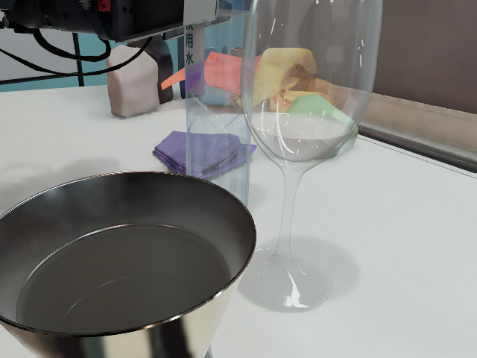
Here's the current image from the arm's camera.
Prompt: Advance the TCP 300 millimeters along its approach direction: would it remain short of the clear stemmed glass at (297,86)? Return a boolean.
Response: false

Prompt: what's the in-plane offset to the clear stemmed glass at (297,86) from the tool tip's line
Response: It needs 63 millimeters to the right and 62 millimeters up.

